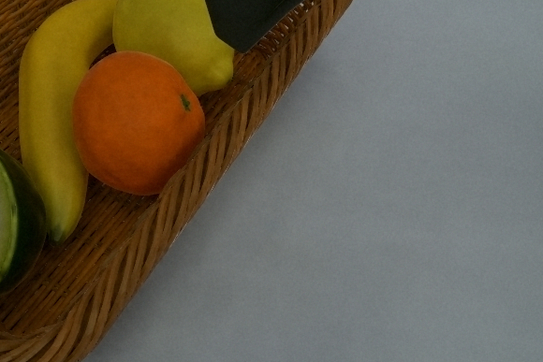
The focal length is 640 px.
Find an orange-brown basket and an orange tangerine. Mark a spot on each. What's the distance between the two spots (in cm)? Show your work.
Orange-brown basket: at (110, 277), depth ≈ 22.8 cm
Orange tangerine: at (137, 128), depth ≈ 29.0 cm
Gap across the image ≈ 5.0 cm
Depth gap = 29.0 - 22.8 = 6.2 cm
Straight-line distance = √(gap across the image² + depth gap²) = √(5.0² + 6.2²) = 8.0 cm
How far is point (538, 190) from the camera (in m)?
0.35
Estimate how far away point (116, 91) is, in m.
0.29
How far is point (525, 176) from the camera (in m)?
0.35
